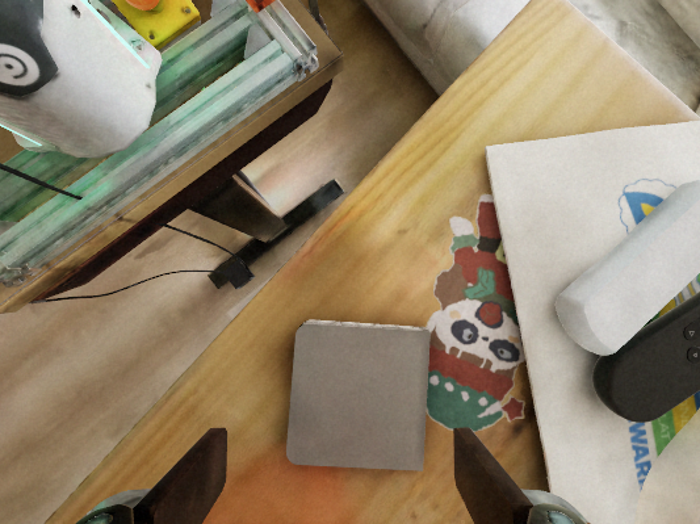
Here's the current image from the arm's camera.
pointing at pixel 63,508: required horizontal and vertical move
In cm, please. -> left: 15.2 / down: 5.8
From fingertips to the small book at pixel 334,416, what's the distance? In cm, please. Number only. -> 2.3
Project the fingertip-to-pixel 407,189 vector onto the approach axis: how long is it? In cm, please. Number only. -> 3.6
Left/right offset of pixel 407,189 with respect to the end effector? In cm, please. -> right: 3.7
Sideways adjustment for pixel 485,213? In cm, please. -> right: 8.4
Looking at the wrist camera feed, what's the up/down separation between pixel 485,213 and the gripper's pointing line? In cm, please. -> up: 10.5
